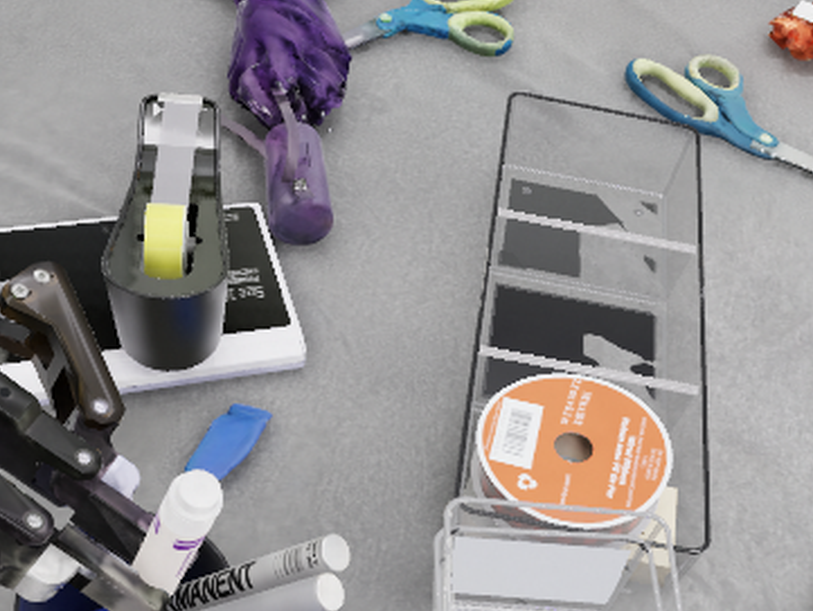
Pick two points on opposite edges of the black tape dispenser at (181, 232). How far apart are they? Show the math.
Physical size: about 5.8 cm
Edges: (113, 232), (225, 232)
Apparent size = 225 - 113 = 112 px
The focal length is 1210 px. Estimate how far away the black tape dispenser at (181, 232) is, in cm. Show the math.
Distance from the camera = focal length * physical size / apparent size = 1210 * 5.8 / 112 = 62.7 cm
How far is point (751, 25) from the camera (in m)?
0.970
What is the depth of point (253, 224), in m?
0.726
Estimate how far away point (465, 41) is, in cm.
88.5
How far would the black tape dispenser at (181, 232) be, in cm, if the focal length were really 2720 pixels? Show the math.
Distance from the camera = focal length * physical size / apparent size = 2720 * 5.8 / 112 = 140.9 cm
